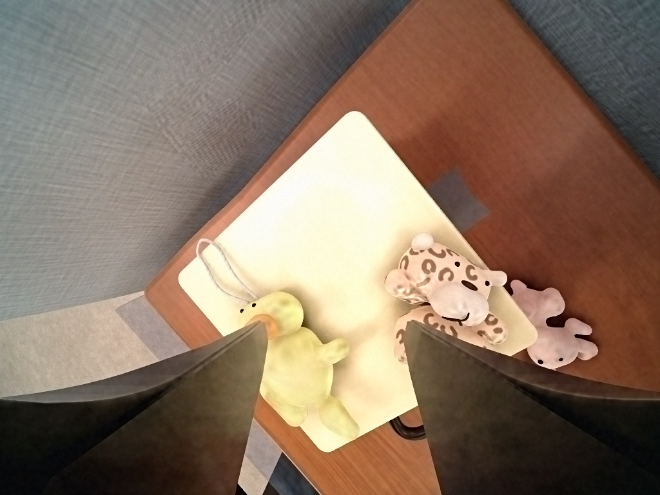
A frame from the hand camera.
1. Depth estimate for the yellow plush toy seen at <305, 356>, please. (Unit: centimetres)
17.4 cm
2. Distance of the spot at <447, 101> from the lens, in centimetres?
24.3 cm
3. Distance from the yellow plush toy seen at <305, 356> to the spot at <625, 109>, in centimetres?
25.2 cm
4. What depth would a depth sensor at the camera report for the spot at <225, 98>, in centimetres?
26.0 cm
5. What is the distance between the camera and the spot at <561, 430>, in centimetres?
4.4 cm
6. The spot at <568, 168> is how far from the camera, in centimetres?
23.5 cm
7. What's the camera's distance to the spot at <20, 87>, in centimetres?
16.8 cm
